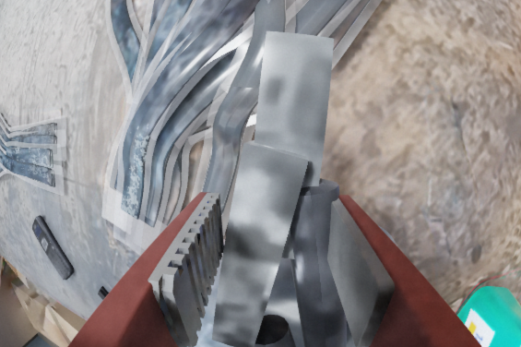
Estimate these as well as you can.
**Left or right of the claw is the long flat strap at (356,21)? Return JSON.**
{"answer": "right"}

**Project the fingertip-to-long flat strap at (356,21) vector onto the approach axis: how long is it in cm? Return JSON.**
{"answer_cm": 11.9}

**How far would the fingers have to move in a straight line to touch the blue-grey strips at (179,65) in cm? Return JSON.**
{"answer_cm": 16.0}

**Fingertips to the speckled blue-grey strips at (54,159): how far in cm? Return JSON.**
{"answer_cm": 33.6}

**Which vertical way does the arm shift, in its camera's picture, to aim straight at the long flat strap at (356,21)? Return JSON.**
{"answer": "up"}

